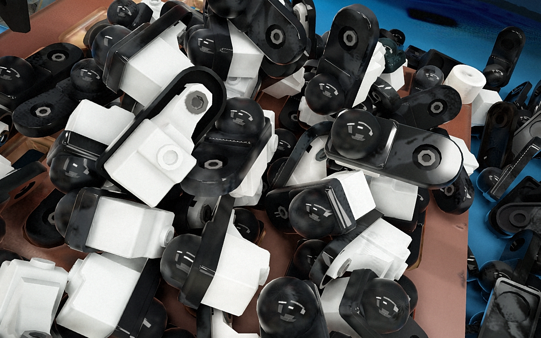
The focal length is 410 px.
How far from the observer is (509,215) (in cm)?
27.7

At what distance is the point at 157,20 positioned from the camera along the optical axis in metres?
0.172

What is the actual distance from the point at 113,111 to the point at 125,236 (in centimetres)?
5.5

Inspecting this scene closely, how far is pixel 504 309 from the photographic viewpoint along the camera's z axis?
0.212m

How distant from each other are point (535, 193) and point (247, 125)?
9.30 inches

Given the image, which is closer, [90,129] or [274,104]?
[90,129]

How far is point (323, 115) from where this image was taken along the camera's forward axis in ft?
0.698

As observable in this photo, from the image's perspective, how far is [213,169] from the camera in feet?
0.459

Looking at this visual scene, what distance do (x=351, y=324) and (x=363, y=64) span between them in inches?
4.27

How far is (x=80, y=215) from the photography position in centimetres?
13.7

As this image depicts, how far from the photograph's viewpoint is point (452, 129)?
284mm

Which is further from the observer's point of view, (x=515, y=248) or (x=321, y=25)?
(x=321, y=25)

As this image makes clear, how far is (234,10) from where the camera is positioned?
0.602 feet

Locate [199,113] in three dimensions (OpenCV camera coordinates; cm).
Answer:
(-2.6, -2.0, 14.7)

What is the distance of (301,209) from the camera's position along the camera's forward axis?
0.156 meters

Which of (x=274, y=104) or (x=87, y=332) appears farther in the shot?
(x=274, y=104)

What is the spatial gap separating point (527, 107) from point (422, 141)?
0.828ft

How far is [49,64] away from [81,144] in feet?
0.314

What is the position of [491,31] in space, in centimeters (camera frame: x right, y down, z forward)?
(26.4, -16.4, 48.6)

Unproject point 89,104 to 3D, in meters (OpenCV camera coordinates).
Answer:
(-0.070, -0.025, 0.158)

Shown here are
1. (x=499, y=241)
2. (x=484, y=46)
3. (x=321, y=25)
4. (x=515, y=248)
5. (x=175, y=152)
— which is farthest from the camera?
(x=484, y=46)

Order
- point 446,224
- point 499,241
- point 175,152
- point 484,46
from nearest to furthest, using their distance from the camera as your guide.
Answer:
point 175,152, point 446,224, point 499,241, point 484,46

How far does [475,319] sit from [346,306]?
0.117 m
